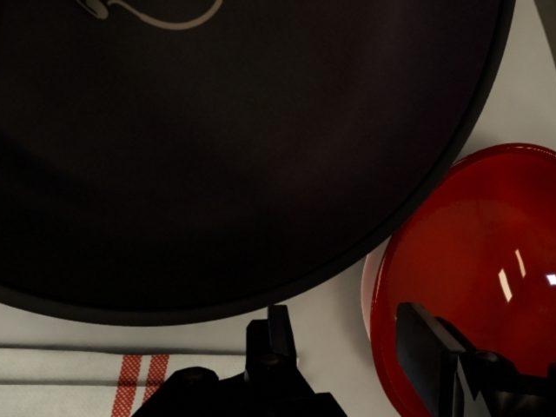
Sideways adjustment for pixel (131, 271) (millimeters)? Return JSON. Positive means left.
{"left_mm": 82}
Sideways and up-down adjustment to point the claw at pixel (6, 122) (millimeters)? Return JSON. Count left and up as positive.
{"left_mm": 137, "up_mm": 68}
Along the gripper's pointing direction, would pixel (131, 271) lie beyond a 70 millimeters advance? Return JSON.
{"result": false}
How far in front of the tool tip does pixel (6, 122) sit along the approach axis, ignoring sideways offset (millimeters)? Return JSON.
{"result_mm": 59}
